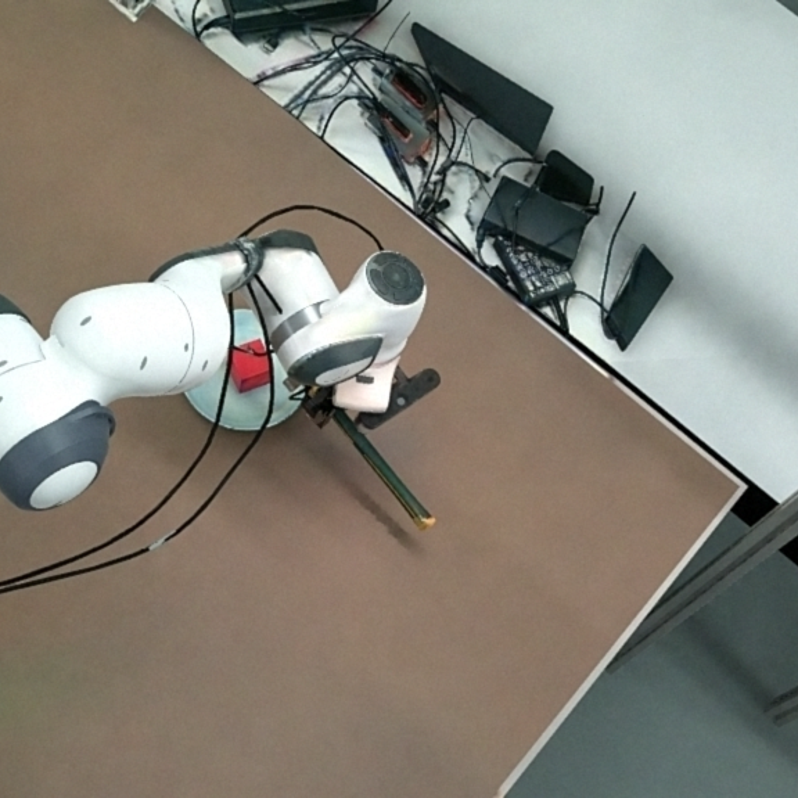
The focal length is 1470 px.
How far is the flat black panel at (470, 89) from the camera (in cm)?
235.4
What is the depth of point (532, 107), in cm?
229.9
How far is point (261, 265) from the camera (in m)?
1.60
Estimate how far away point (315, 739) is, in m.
1.87
